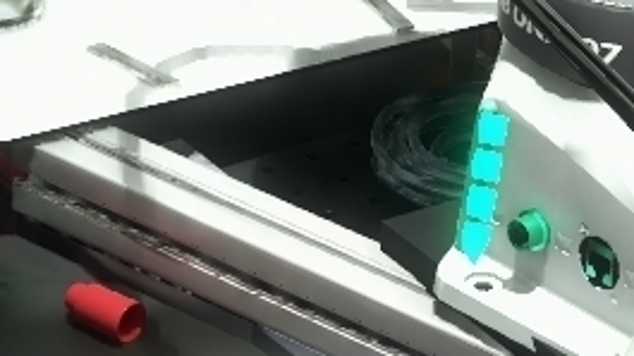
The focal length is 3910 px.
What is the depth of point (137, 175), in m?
1.74
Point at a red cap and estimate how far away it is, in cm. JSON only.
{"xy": [87, 299], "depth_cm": 170.5}
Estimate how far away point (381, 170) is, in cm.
182.9
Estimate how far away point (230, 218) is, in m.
1.71
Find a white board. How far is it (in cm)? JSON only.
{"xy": [94, 44], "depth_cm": 183.4}
